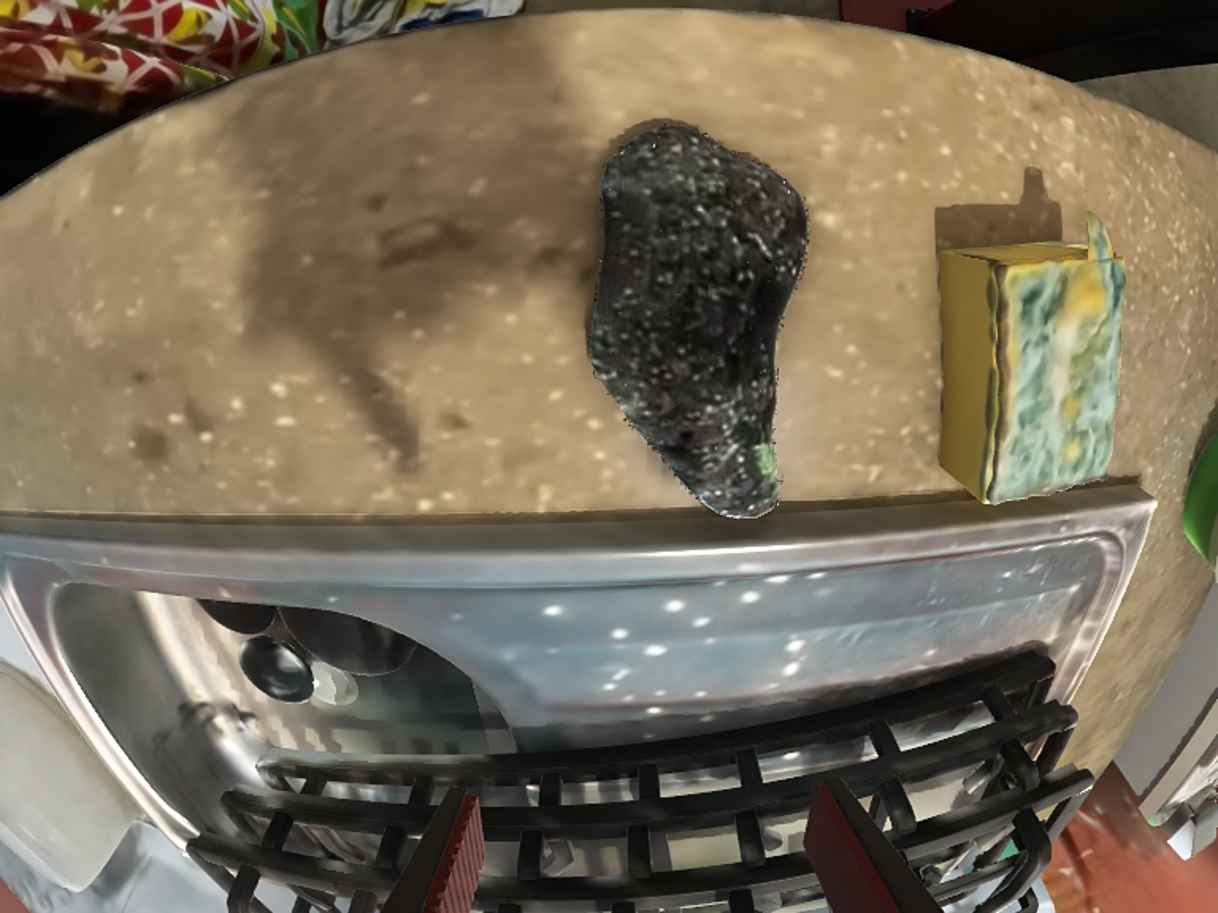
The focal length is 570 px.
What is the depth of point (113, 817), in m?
0.327
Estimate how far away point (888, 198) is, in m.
0.186
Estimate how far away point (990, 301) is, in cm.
16.5
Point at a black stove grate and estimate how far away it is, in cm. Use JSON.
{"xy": [497, 766], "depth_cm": 26.7}
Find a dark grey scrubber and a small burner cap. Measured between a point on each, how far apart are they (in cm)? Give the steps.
Dark grey scrubber: pixel (693, 341), depth ~ 18.1 cm
Small burner cap: pixel (276, 661), depth ~ 37.2 cm
Gap in the image plane ~ 34.7 cm
Depth gap = 37.2 - 18.1 = 19.1 cm
Straight-line distance = sqrt(gap in the image plane**2 + depth gap**2) = sqrt(34.7**2 + 19.1**2) = 39.6 cm
